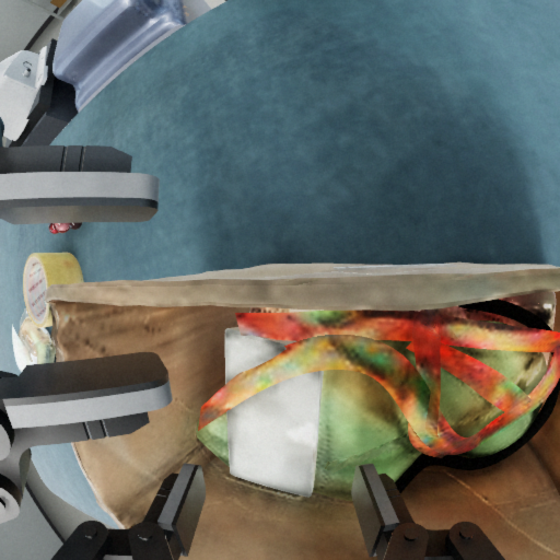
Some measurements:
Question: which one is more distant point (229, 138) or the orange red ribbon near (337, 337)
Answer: point (229, 138)

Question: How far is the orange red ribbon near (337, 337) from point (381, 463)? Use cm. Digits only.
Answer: 7.3

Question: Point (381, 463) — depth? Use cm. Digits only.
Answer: 12.0

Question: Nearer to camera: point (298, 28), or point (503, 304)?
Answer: point (503, 304)

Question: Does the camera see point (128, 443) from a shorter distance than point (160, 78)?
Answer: Yes

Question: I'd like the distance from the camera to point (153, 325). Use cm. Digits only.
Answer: 12.4

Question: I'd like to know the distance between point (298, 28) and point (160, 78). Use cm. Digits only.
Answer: 15.5

